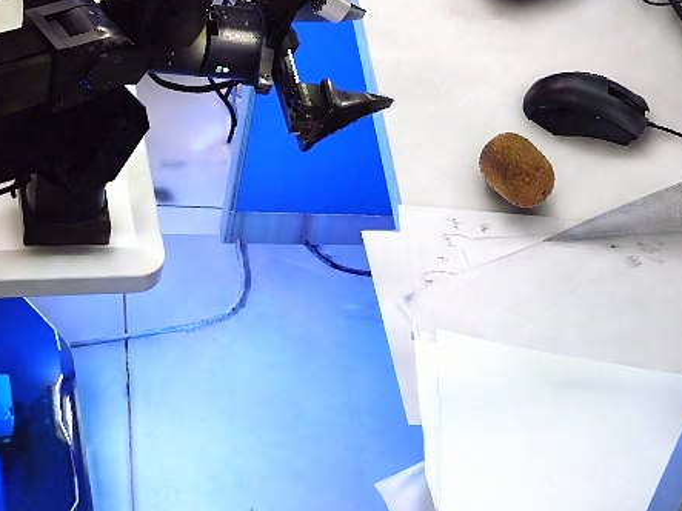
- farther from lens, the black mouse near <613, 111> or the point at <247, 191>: the point at <247, 191>
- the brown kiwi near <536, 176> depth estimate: 165 centimetres
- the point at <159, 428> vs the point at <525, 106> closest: the point at <525, 106>
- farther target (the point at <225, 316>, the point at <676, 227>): the point at <225, 316>
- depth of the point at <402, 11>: 185 centimetres
